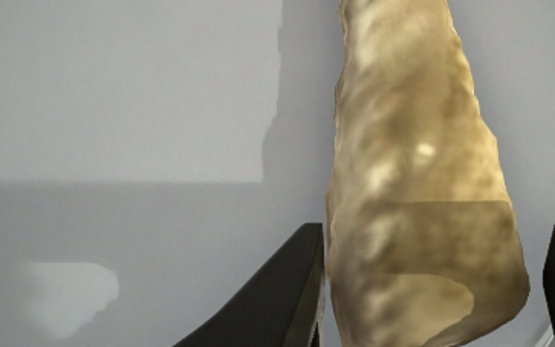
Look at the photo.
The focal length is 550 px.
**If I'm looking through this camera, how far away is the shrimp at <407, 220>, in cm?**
About 8.0 centimeters

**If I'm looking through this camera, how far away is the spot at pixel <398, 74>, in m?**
About 0.088 meters

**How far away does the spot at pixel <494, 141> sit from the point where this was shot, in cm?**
About 8.4 centimeters

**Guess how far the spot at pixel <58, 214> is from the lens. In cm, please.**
About 10.2 centimeters

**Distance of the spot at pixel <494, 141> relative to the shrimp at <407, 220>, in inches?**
About 0.8 inches

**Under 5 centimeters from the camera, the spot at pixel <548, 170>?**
No

